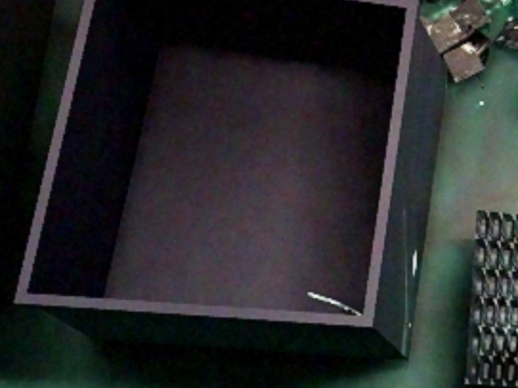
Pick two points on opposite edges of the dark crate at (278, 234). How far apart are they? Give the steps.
Real span ~ 44.1 cm
Opposite edges: (52, 138), (431, 194)
Span in the image = sqrt((431 - 52)**2 + (194 - 138)**2) = 383 px
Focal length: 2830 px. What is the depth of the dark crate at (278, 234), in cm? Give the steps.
Distance = focal length * real span / span in the image = 2830 * 44.1 / 383 = 325.9 cm
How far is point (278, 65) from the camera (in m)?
3.429
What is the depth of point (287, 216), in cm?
338.9
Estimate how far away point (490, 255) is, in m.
3.228
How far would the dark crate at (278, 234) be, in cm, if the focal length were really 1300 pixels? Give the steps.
Distance = focal length * real span / span in the image = 1300 * 44.1 / 383 = 149.7 cm
